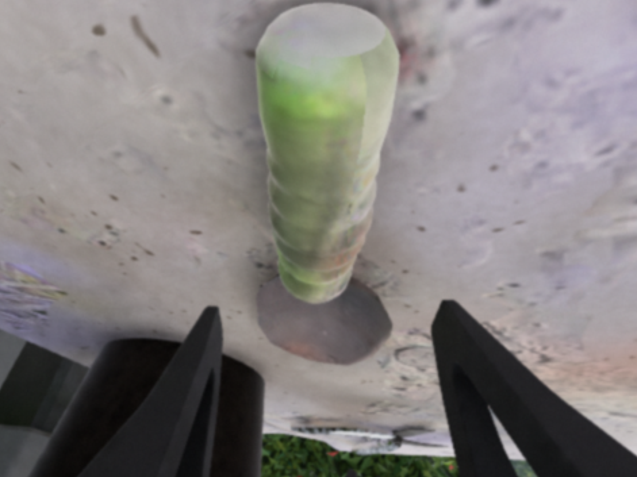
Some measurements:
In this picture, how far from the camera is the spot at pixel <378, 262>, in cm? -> 19.8 centimetres.
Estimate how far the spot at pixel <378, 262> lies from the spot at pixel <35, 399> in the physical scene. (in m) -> 0.545 metres.
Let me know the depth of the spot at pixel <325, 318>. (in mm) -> 247 millimetres.
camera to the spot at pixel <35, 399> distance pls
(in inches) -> 19.8 inches.
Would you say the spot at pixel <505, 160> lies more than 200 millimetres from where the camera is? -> No.
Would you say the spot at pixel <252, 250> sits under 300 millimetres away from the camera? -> Yes.
